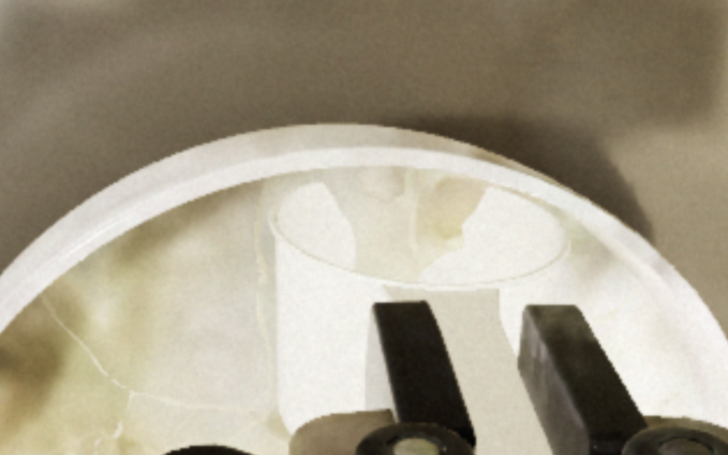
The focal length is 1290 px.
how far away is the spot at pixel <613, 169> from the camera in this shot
29.8 cm.
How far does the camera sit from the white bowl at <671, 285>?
22.8 cm.
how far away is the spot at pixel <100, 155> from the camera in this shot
27.0 cm.
